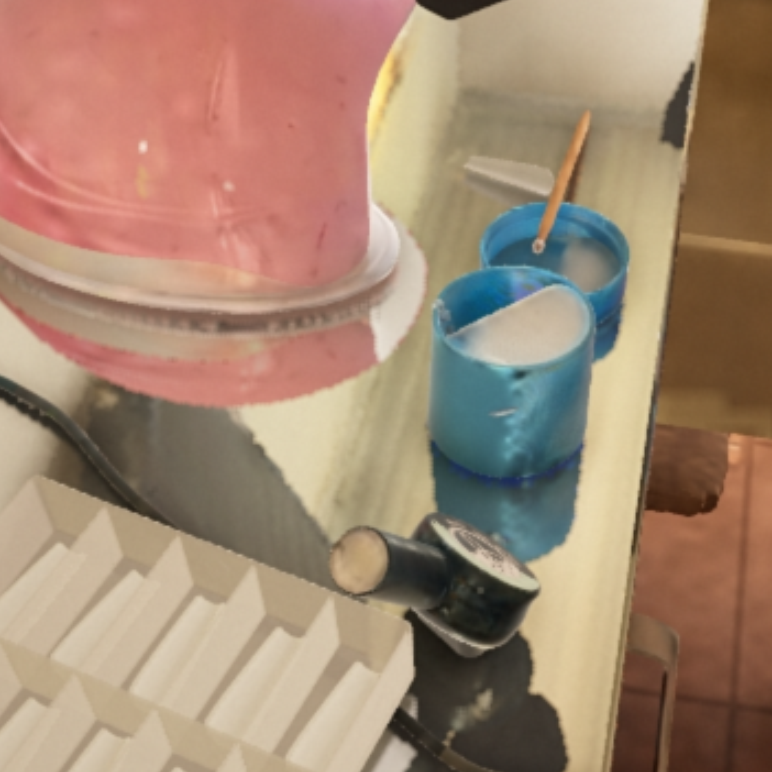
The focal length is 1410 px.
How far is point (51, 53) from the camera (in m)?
0.504
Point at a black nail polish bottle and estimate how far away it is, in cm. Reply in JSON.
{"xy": [495, 581], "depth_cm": 41.7}
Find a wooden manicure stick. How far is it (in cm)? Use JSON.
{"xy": [581, 135], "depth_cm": 60.9}
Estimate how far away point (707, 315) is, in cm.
72.2
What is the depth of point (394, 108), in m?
0.634
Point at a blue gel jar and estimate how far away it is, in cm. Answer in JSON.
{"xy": [522, 388], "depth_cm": 46.2}
